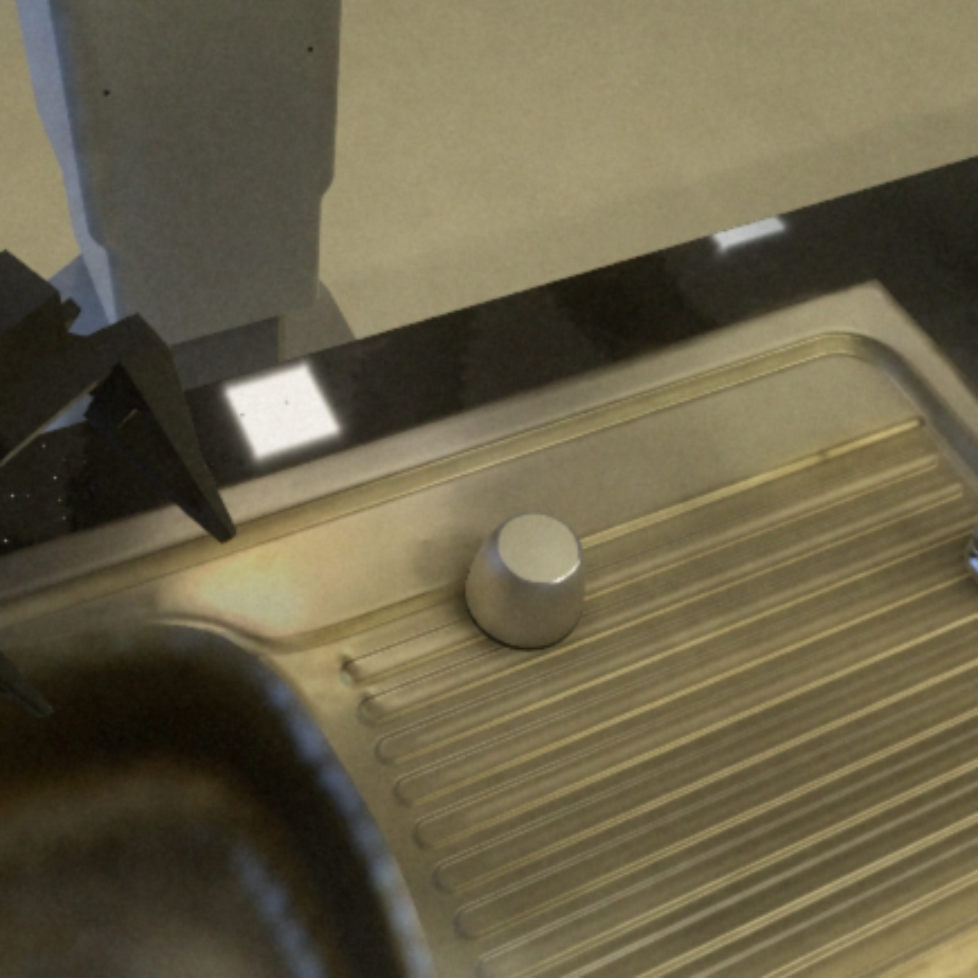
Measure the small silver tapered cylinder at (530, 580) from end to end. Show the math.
Real span ~ 7.5 cm
Edges: (499, 644), (561, 519)
Span in pixels = sqrt((561 - 499)**2 + (644 - 519)**2) = 140 px
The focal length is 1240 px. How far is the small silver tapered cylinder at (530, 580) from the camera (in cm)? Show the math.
Distance = focal length * real span / span in pixels = 1240 * 7.5 / 140 = 66.4 cm
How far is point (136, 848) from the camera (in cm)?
76.2
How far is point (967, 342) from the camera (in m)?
0.807
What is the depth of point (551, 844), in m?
0.605
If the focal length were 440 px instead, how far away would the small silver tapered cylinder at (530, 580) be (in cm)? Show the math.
Distance = focal length * real span / span in pixels = 440 * 7.5 / 140 = 23.6 cm
